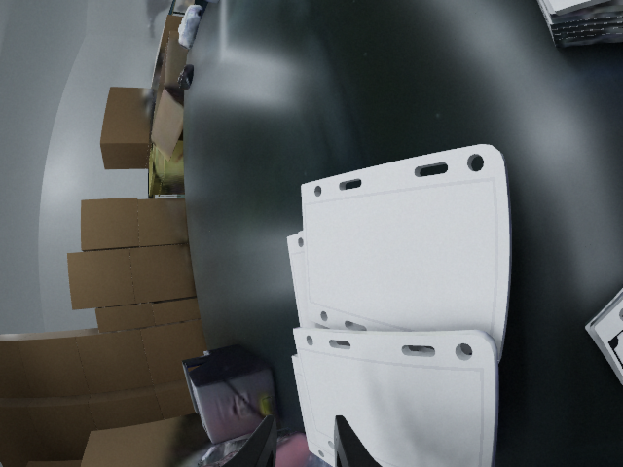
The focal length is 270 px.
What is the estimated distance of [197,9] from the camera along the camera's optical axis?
92.4 cm

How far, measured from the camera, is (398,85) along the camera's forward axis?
208mm

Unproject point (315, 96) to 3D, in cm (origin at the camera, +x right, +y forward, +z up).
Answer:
(0.5, 30.1, 16.4)

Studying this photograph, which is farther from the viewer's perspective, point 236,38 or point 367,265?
point 236,38

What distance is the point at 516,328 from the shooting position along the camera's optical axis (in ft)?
0.467

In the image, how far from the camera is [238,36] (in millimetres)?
512

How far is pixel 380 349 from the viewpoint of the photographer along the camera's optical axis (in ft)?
0.421

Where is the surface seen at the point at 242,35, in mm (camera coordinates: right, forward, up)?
(-153, 488, 442)

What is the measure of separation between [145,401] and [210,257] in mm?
1465

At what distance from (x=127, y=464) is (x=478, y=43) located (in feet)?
2.742

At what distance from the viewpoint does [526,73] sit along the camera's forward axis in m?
0.120

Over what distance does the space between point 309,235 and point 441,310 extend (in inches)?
4.35

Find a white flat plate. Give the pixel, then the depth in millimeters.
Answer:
(606, 321), 81 millimeters

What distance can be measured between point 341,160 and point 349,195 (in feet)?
0.406

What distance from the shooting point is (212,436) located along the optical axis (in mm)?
360

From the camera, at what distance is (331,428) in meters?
0.164

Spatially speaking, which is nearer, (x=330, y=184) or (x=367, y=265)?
(x=367, y=265)

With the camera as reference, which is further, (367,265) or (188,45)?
(188,45)
